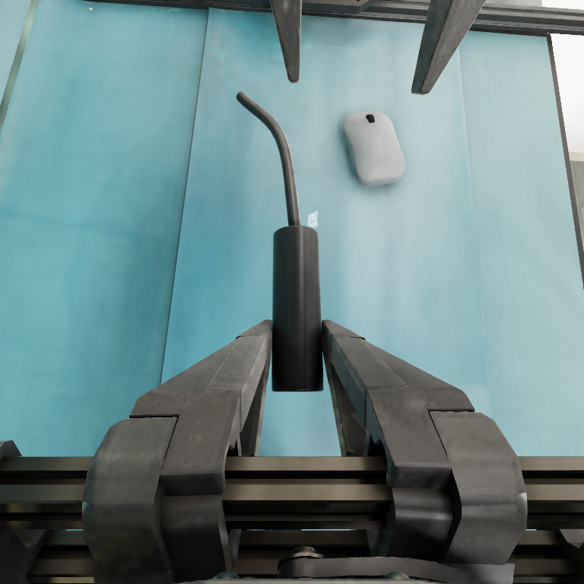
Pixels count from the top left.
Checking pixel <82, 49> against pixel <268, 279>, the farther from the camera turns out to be pixel <82, 49>.
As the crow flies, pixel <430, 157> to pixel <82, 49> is 0.469 m.
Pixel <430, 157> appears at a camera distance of 0.416 m.
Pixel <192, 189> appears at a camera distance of 0.397 m.
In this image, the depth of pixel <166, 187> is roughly 0.399 m.
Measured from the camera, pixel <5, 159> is 0.393 m away.
